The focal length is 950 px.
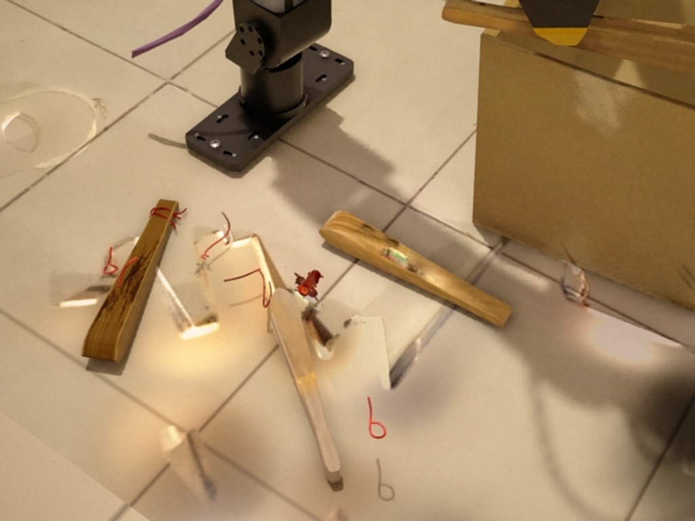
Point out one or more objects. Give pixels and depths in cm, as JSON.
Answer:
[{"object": "yellow brown tapered stick", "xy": [110, 317], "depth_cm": 78.3}]

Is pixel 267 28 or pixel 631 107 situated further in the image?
pixel 267 28

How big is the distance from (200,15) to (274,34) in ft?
0.232

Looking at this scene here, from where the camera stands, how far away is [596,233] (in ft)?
2.692

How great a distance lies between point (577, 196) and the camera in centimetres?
80.2

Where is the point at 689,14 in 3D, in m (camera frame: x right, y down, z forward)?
(0.367, -0.264, 1.025)

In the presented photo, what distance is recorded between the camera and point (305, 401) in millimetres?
742

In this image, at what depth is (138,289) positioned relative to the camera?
0.807 m

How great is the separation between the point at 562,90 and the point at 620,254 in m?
0.170

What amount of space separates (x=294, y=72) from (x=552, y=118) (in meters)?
0.281

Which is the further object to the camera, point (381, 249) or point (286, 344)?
point (381, 249)

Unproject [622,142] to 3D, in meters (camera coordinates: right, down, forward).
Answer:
(0.212, -0.091, 0.739)

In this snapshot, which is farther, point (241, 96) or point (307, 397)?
point (241, 96)

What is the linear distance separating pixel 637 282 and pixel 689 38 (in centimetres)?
25.5

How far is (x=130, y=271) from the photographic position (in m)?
0.822

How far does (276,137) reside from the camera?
94.9 cm

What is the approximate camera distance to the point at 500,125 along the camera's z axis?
0.790 meters

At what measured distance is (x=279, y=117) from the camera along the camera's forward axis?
0.951m
